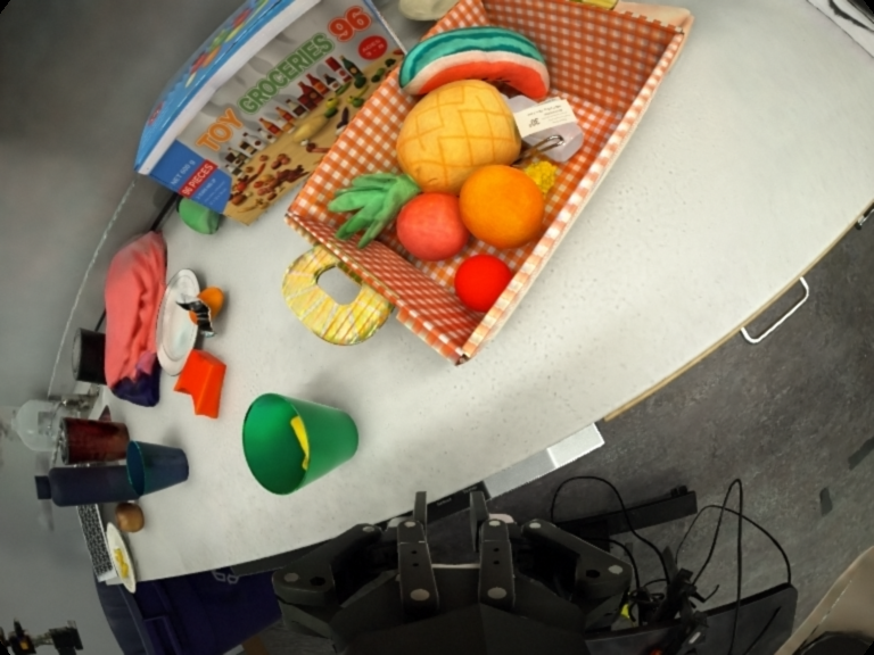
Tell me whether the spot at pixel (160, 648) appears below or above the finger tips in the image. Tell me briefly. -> In the image, the spot at pixel (160, 648) is below the finger tips.
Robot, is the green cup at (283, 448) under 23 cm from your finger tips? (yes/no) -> yes
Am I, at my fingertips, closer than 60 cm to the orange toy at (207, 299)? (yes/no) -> yes
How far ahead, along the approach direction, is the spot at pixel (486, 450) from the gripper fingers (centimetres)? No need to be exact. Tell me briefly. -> Around 7 cm forward.
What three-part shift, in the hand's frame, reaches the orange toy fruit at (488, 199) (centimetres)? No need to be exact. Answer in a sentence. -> I'd say 2 cm right, 18 cm up and 2 cm forward.
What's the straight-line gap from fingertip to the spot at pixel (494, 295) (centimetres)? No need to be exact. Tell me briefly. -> Close to 14 cm.
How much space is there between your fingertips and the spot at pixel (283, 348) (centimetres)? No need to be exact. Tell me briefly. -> About 25 cm.
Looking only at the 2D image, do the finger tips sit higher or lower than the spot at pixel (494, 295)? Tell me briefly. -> In the 2D image, the finger tips appear lower than the spot at pixel (494, 295).
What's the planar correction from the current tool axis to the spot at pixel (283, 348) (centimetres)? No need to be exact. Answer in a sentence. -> To line the gripper up with the spot at pixel (283, 348) in its own frame, it should move 17 cm left and 8 cm up.
